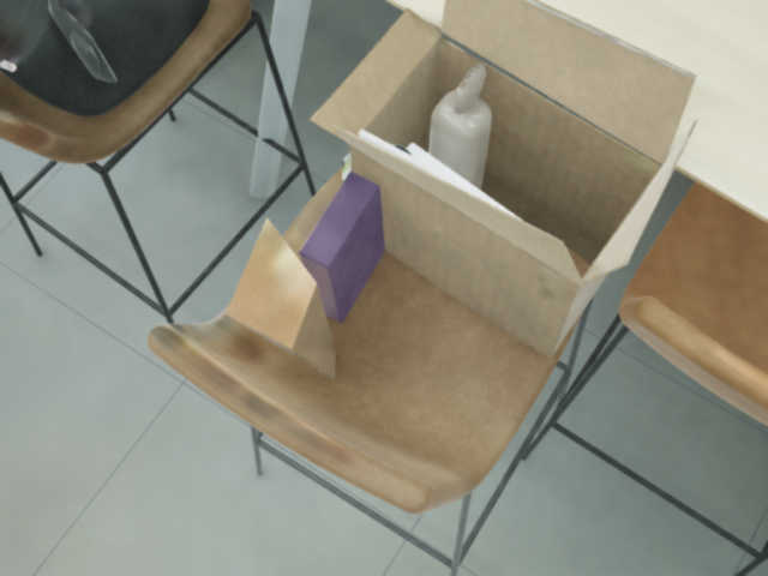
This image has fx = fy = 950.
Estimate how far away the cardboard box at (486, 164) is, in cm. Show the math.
Actual size ≈ 41.4 cm
Endpoints: (415, 269), (584, 22)
Size in pixels = sqrt((584 - 415)^2 + (269 - 22)^2) = 299 px
Distance = focal length * actual size / size in pixels = 950 * 41.4 / 299 = 131.5 cm
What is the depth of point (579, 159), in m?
1.278
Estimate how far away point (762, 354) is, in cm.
135.8
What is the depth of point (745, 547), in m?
1.758
